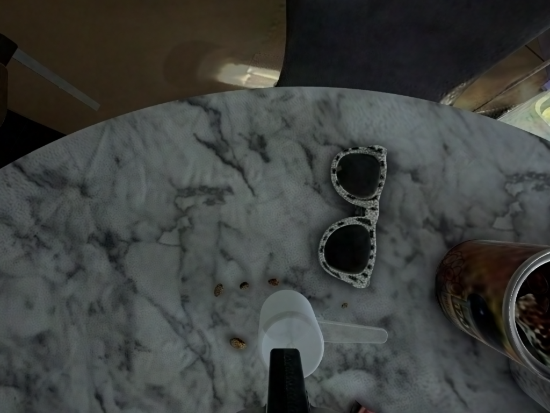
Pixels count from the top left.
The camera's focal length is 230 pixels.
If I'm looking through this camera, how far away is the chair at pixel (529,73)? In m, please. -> 0.746 meters
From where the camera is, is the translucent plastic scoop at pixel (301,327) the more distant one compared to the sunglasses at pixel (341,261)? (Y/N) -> N
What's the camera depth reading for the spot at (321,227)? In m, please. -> 0.201 meters
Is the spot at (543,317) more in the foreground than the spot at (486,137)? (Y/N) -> Y
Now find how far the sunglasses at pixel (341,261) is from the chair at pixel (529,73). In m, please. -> 1.080 meters
